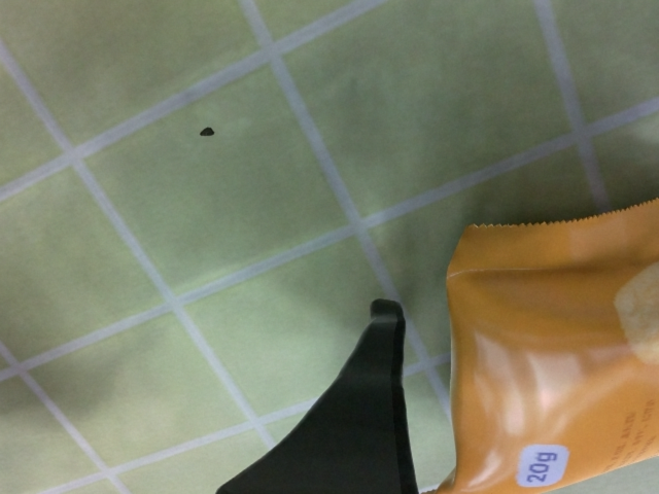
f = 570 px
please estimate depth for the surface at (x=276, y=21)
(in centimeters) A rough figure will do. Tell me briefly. I'd estimate 10 centimeters.
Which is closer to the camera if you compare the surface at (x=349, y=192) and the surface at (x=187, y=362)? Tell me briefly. The surface at (x=349, y=192) sits closer.
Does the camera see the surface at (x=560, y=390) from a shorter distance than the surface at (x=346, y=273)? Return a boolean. true
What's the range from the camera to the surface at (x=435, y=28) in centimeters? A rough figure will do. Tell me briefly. That's 10 centimeters.
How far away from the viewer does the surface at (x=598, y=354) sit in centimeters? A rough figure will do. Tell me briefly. Maybe 9 centimeters.
